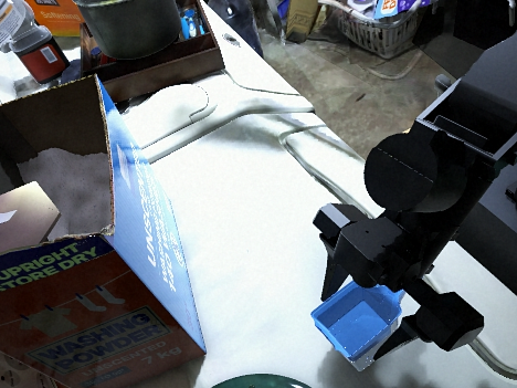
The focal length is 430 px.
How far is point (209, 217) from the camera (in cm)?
68.8
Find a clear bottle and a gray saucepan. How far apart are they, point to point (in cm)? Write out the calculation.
Clear bottle: at (34, 46), depth ~ 96.7 cm
Gray saucepan: at (125, 23), depth ~ 83.5 cm
Offset in the image plane ~ 24.8 cm
Depth offset = 96.7 - 83.5 = 13.2 cm
Distance = sqrt(offset in the image plane**2 + depth offset**2) = sqrt(24.8**2 + 13.2**2) = 28.1 cm
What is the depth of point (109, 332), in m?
0.45
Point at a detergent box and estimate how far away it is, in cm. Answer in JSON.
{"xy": [94, 242], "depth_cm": 34.7}
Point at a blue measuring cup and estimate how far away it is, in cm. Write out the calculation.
Position in the image: (334, 317)
Edges: (343, 287), (382, 336)
Apparent size = sqrt((382 - 343)**2 + (336 - 287)**2) = 63 px
True size ~ 6.5 cm
Distance from the camera = focal length * true size / apparent size = 430 * 6.5 / 63 = 44.4 cm
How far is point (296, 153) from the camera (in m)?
0.76
